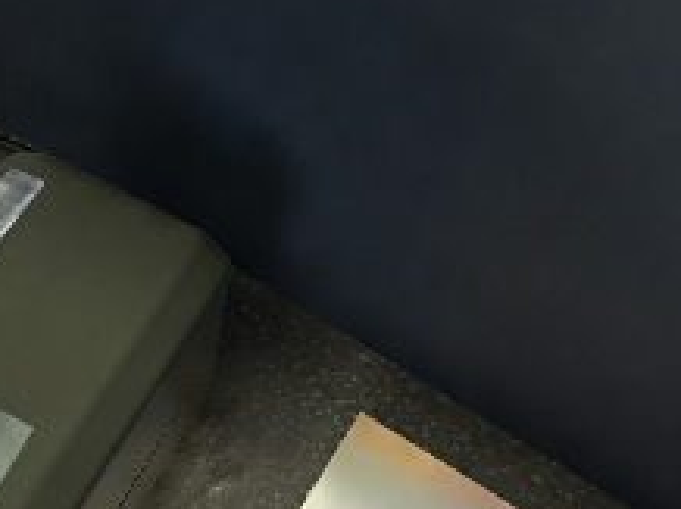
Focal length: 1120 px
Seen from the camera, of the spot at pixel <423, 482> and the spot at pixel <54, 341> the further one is the spot at pixel <423, 482>.
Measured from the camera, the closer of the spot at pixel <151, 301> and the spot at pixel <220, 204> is the spot at pixel <151, 301>.
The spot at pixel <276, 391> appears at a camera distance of 42 centimeters.
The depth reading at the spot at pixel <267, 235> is 42 centimeters.
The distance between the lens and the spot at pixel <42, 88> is 43 centimeters.
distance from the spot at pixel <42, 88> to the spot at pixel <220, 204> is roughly 8 centimeters
